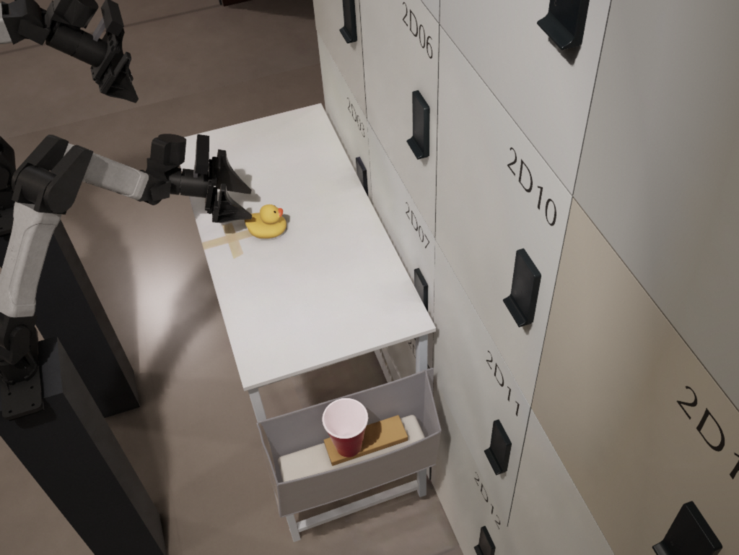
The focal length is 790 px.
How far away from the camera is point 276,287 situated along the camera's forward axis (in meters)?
1.663

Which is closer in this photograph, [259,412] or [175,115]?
[259,412]

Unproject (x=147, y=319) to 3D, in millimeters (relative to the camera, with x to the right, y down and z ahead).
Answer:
(-735, 137, 2607)

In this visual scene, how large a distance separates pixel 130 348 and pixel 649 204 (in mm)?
2096

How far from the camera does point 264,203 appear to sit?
72.30 inches

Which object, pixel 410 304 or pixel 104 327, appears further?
pixel 104 327

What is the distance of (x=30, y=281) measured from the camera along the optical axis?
4.566ft

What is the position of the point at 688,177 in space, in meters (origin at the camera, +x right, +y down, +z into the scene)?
(0.266, -0.083, 0.657)

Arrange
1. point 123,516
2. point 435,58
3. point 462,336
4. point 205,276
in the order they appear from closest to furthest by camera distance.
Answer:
point 435,58, point 462,336, point 123,516, point 205,276

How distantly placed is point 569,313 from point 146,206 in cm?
230.1

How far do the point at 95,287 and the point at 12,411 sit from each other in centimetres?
134.0

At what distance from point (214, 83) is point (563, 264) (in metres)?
2.816

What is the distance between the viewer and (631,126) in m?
0.717

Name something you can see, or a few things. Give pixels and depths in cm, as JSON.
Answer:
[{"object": "box", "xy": [382, 439], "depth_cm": 170.7}, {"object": "red cup", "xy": [344, 419], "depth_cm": 168.5}, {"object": "locker door", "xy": [393, 39], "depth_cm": 133.6}, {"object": "yellow duck toy", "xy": [266, 221], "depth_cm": 172.8}]

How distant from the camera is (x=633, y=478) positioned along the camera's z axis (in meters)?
0.922

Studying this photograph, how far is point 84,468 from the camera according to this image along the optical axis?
165.0 cm

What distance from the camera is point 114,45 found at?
1596 mm

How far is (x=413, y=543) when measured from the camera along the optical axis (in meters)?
2.063
